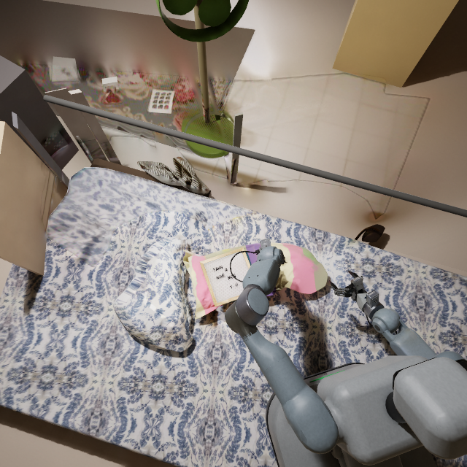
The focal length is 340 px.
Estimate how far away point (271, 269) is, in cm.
115.5
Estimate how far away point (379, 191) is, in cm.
141.7
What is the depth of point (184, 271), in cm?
170.4
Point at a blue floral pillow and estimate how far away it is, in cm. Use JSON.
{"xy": [157, 291], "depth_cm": 155.7}
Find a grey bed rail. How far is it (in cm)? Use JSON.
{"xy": [236, 134], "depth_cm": 167.2}
